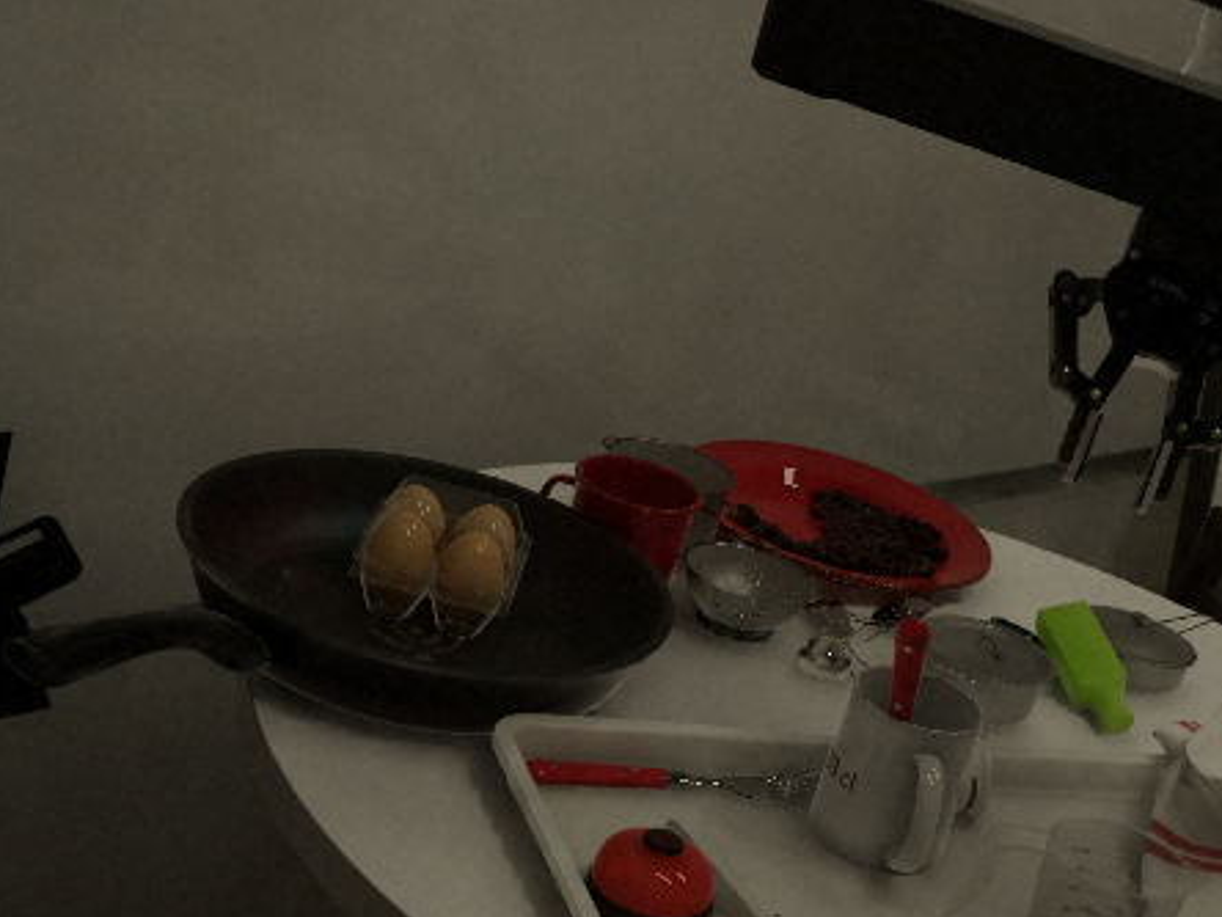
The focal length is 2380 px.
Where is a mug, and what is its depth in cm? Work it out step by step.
Location: (909, 797)
Edge pixels: (830, 749), (960, 792)
Span in the image = sqrt((960 - 830)**2 + (792 - 749)**2) = 137 px
True span ~ 7.9 cm
Distance = focal length * true span / span in the image = 2380 * 7.9 / 137 = 137.2 cm
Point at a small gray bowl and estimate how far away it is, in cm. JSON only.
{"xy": [769, 596], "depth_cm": 167.7}
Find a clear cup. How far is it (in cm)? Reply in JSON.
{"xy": [1102, 866], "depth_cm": 133.2}
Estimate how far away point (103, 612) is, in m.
1.738
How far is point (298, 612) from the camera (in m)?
1.470
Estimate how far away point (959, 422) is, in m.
2.548
